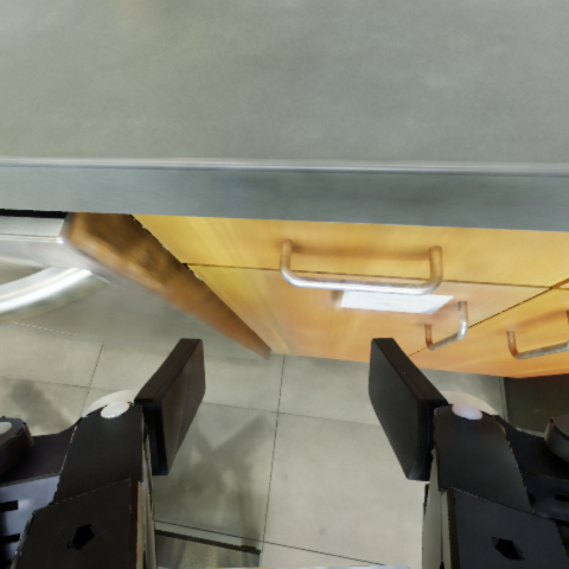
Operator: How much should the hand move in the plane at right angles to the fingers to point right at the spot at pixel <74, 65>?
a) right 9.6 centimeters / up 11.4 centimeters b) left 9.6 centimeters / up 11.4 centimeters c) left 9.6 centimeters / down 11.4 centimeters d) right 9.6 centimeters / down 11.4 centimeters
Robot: b
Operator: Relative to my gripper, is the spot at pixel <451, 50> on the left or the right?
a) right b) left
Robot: a
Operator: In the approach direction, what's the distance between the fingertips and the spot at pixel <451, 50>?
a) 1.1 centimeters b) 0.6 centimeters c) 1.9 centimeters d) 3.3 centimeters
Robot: d
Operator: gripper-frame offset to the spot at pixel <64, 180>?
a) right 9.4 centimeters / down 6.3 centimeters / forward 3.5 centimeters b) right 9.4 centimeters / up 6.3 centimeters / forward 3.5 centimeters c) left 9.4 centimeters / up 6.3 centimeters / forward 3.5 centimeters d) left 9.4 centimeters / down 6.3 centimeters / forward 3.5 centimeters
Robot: c
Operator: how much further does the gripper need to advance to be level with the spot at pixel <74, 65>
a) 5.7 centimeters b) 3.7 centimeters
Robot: a
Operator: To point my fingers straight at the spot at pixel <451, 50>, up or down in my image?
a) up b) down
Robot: a
